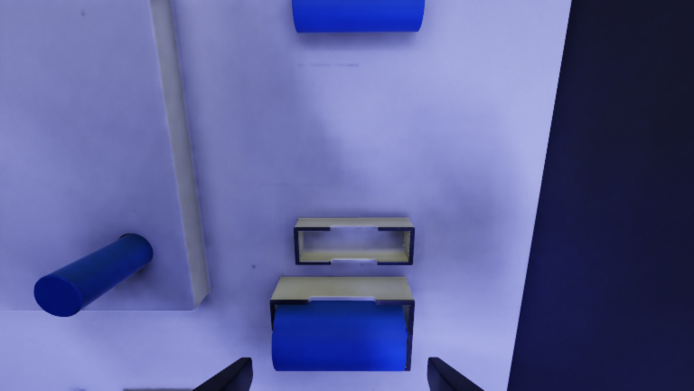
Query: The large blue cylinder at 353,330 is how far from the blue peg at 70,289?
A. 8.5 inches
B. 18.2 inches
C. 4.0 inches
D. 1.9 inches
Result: C
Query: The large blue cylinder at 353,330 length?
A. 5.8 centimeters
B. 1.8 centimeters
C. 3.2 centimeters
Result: A
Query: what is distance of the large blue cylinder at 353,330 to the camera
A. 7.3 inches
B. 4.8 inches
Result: B
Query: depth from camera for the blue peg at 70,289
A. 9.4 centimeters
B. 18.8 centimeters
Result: A
